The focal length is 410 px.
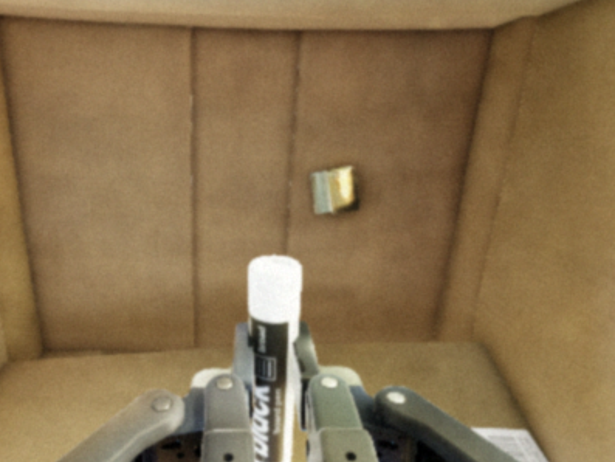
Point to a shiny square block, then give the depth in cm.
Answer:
[340, 199], 42.0 cm

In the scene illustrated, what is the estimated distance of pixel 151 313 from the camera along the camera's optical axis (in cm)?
43.7

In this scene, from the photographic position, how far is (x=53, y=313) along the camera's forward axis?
41.8cm

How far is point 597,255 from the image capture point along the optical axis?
288 millimetres

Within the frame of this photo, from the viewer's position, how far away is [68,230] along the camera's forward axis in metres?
0.397

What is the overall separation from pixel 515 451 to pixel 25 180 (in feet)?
1.582

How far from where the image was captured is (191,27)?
371 mm

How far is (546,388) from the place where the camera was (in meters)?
0.325

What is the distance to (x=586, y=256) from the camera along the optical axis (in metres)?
0.296

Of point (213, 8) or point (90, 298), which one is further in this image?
point (90, 298)

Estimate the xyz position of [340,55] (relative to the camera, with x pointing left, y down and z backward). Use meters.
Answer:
(-0.027, -0.163, -0.397)

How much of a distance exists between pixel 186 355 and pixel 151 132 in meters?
0.214

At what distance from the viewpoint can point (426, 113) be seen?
42.6cm

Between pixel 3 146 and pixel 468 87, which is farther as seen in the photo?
pixel 468 87

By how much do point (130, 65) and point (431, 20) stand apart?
10.43 inches

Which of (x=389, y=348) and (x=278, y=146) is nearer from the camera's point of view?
(x=389, y=348)

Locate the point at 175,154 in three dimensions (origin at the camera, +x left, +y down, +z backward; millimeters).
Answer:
(132, -76, -395)

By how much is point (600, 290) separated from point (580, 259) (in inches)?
0.94
